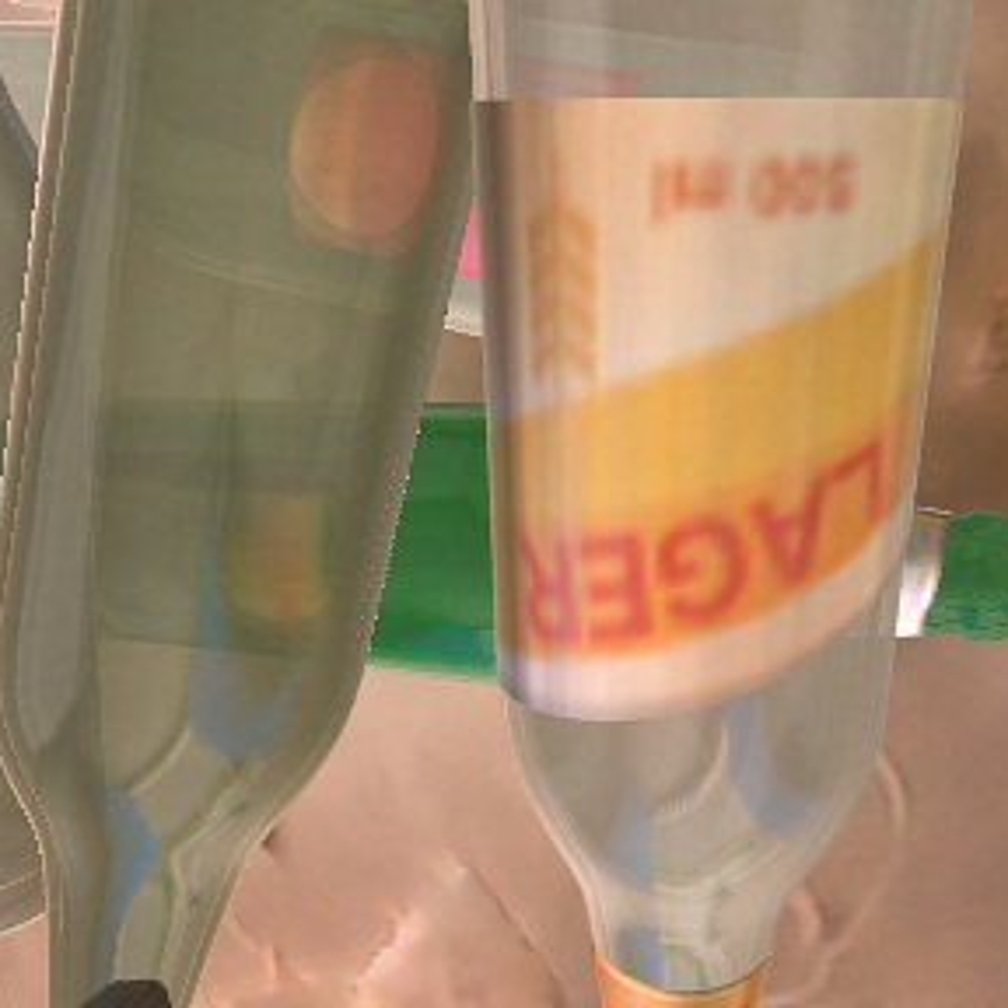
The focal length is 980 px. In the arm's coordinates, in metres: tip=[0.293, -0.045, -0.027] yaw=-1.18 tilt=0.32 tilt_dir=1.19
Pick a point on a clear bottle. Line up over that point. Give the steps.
Clear bottle: pixel (666, 246)
Going straight down, the gripper lands at: (713, 767)
Gap right in the picture ≈ -0.005 m
Gap up in the picture ≈ 0.077 m
Picture right, in the arm's axes = (cos(yaw), sin(yaw)) = (cos(-1.18), sin(-1.18)) = (0.381, -0.925)
Picture up, in the arm's axes = (-sin(yaw), cos(yaw)) = (0.925, 0.381)
Move = gap right · picture right + gap up · picture up = -0.005 · (0.381, -0.925) + 0.077 · (0.925, 0.381) = (0.069, 0.034) m
Goal = tip + move = (0.293, -0.045) + (0.069, 0.034) = (0.362, -0.011) m
Distance to move = √(0.069² + 0.034²) = 0.077 m
Already lined up (within 0.02 m)? 0.077 ≥ 0.02, so no
